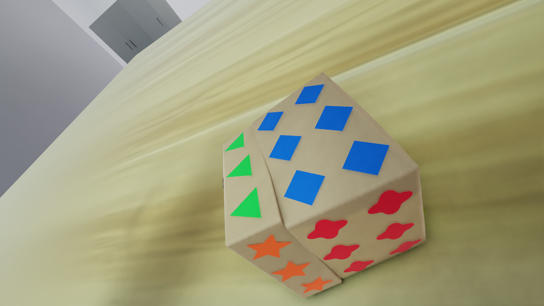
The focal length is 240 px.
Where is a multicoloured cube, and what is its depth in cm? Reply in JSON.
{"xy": [304, 175], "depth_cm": 6.9}
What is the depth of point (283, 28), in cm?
32.2
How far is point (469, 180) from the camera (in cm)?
9.7
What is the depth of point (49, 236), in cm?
29.3
